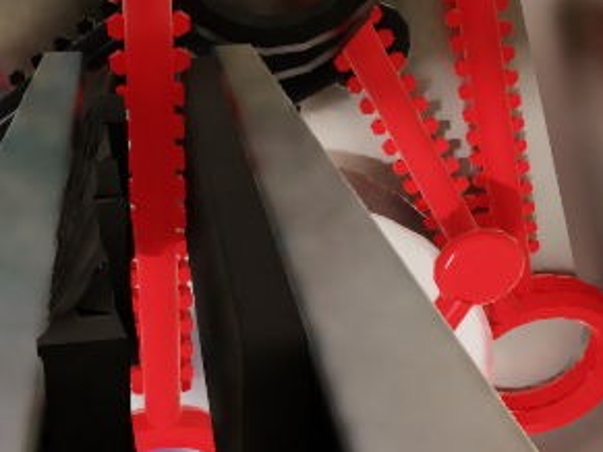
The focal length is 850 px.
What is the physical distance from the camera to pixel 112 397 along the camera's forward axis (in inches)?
1.50

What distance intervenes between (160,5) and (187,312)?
0.118ft

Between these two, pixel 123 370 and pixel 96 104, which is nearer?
pixel 123 370

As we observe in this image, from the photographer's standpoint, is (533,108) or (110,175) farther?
(533,108)

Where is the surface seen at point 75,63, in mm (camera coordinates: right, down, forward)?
(-20, -15, 74)

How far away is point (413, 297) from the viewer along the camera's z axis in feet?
0.14

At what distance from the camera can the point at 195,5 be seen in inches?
3.48

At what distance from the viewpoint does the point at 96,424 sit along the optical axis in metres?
0.04

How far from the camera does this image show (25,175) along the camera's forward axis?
0.05 metres

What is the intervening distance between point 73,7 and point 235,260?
2.45 inches

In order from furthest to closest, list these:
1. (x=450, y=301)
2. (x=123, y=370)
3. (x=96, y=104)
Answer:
(x=450, y=301) → (x=96, y=104) → (x=123, y=370)

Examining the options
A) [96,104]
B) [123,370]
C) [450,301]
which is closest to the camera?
[123,370]

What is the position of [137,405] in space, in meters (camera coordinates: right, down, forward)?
(-0.022, 0.024, 0.113)

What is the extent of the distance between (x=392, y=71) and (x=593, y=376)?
0.204ft

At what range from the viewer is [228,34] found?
9.0 cm

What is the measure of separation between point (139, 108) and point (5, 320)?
0.04 metres

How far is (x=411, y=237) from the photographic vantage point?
107mm

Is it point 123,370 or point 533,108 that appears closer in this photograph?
point 123,370

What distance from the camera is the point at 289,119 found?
0.06 m

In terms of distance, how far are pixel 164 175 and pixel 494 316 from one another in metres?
0.06

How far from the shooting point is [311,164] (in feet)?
0.18

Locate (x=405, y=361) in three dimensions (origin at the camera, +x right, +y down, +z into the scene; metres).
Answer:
(0.004, 0.006, 0.037)
